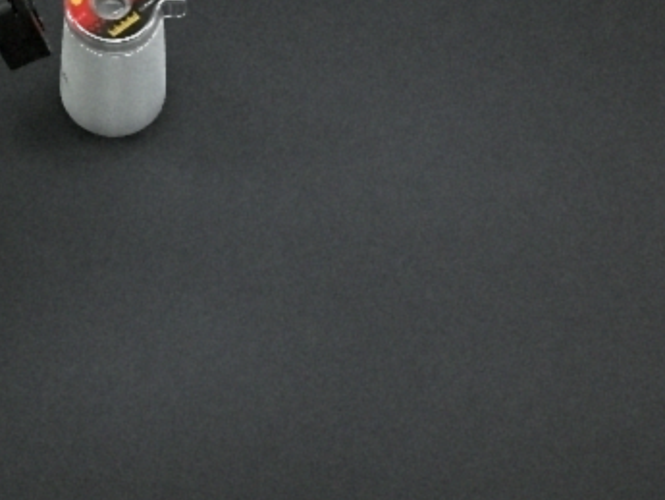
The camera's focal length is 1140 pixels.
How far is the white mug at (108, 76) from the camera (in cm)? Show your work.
Real size ≈ 8.0 cm
Edge pixels: (60, 76), (165, 78)
Size in pixels = √((165 − 60)² + (78 − 76)²) = 105 px
Distance from the camera = focal length × real size / size in pixels = 1140 × 8.0 / 105 = 86.9 cm
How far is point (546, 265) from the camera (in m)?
0.927
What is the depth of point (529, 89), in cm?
98.4
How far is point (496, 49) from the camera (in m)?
0.994
